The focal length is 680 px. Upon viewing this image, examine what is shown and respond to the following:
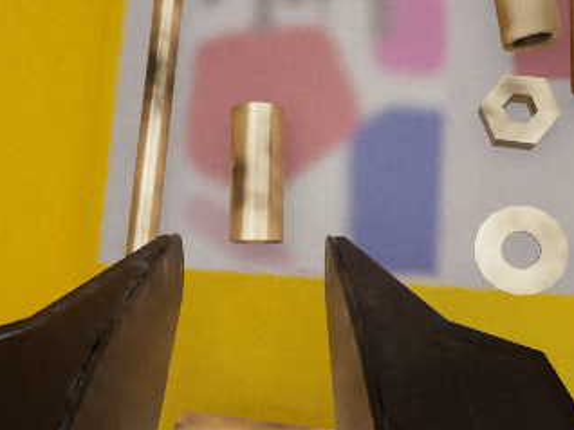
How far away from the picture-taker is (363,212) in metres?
0.105

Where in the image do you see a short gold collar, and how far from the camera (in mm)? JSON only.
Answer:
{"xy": [255, 197], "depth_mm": 100}

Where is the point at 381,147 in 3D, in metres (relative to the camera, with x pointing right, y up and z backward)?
(0.015, 0.011, -0.105)

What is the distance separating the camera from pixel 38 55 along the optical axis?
0.099 metres

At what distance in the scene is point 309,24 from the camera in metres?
0.110

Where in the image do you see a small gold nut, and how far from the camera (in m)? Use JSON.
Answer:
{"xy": [513, 138], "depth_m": 0.097}

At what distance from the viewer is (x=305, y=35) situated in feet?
0.362

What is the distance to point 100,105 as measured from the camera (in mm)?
116

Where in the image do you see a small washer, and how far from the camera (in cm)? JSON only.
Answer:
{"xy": [495, 273], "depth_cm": 9.8}

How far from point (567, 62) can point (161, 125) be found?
63 mm

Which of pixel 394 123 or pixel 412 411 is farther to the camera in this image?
pixel 394 123

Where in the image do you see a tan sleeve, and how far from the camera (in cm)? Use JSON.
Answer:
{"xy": [518, 9], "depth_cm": 9.6}

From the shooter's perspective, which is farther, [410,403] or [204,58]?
[204,58]

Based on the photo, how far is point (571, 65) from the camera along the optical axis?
0.098 meters

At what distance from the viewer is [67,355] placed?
43mm

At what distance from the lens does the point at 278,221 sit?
101 mm

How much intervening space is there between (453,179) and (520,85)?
0.017m

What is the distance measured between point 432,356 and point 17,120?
7.3cm

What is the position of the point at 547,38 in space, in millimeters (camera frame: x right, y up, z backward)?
(39, 26, -100)

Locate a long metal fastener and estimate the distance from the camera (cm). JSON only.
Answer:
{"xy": [156, 121], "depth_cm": 10.8}

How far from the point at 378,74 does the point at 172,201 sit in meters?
0.039
